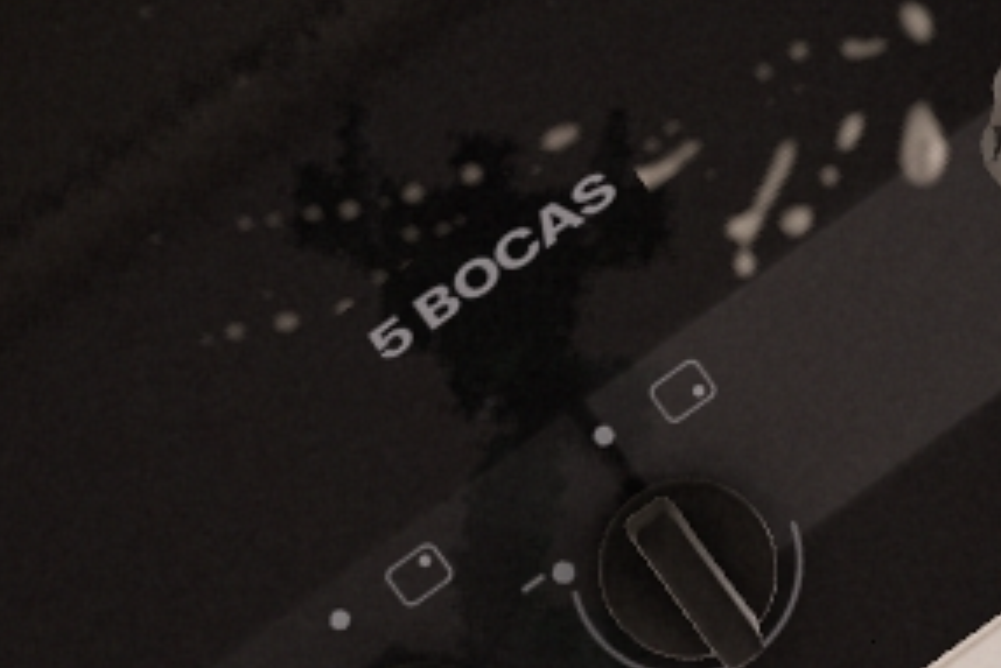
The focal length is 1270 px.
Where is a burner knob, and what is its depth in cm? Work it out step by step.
Pixel: (705, 596)
Opposite edges: (598, 549), (776, 587)
Size in pixels = sqrt((776 - 598)^2 + (587 - 549)^2) = 182 px
Actual size: about 4.0 cm
Depth = focal length * actual size / size in pixels = 1270 * 4.0 / 182 = 27.9 cm
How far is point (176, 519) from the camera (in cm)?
28.3
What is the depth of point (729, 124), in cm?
28.4
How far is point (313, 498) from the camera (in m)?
0.284
